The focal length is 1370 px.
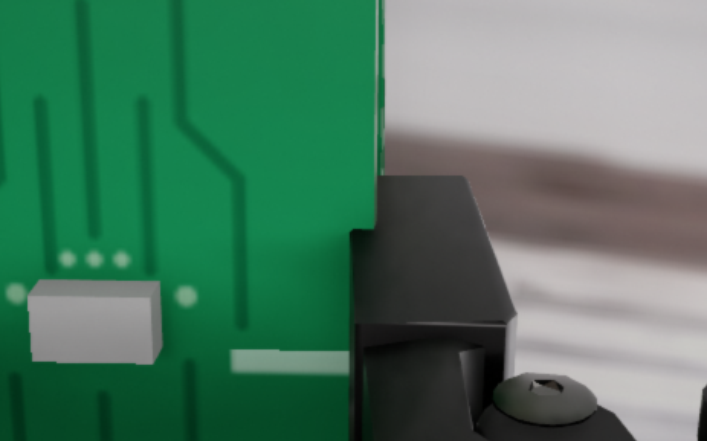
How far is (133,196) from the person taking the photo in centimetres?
7.5

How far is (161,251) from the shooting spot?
0.248 feet

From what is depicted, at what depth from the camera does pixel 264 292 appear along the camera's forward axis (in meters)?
0.076

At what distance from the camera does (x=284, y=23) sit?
0.071 m

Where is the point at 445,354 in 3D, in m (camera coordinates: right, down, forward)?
(0.004, 0.006, 0.061)

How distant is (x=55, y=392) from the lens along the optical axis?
0.079m

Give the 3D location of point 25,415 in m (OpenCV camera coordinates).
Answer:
(-0.019, 0.011, 0.079)

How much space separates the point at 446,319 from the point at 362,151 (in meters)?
0.013

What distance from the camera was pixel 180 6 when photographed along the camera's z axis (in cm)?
7.1

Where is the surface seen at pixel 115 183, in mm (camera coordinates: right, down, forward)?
(-13, -2, 75)

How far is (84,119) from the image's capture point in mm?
74

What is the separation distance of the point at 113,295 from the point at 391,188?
17 mm

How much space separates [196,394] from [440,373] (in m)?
0.023

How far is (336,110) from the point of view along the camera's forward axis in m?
0.073

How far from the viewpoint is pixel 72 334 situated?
7.5 centimetres

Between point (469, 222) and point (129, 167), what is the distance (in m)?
0.019

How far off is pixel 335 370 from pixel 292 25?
2.0 cm
